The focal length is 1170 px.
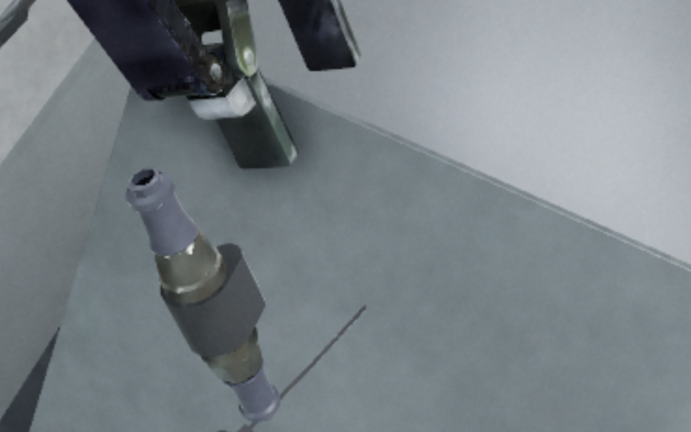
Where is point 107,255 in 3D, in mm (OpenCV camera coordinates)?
(-90, 15, 439)

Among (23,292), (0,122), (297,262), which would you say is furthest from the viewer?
(0,122)

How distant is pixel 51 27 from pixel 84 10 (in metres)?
1.44

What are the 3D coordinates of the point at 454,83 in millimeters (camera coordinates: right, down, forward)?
(69, -84, 738)

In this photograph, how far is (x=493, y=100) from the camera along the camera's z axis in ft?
2.41

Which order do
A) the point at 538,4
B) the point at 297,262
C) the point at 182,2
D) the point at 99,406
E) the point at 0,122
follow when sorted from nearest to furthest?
the point at 182,2 → the point at 297,262 → the point at 99,406 → the point at 538,4 → the point at 0,122

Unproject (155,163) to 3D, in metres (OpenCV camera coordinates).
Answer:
(-0.068, -0.019, 0.419)

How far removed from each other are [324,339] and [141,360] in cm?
7.6

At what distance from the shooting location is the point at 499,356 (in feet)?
1.35

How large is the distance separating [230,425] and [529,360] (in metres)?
0.12

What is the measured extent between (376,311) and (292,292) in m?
0.03

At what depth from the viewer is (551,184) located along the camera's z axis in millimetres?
718

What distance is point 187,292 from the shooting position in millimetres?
254

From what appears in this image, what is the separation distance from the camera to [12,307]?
26.61 inches

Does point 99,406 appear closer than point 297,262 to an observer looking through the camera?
No

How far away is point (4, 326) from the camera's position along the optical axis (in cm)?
67.2

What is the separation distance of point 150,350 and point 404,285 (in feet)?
0.35

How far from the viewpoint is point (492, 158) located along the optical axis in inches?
28.43

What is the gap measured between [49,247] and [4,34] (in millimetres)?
468

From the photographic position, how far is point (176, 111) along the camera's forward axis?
16.12 inches

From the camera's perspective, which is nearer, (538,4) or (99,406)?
(99,406)

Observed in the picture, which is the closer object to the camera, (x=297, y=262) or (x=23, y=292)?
(x=297, y=262)

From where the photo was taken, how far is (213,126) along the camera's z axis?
0.41m
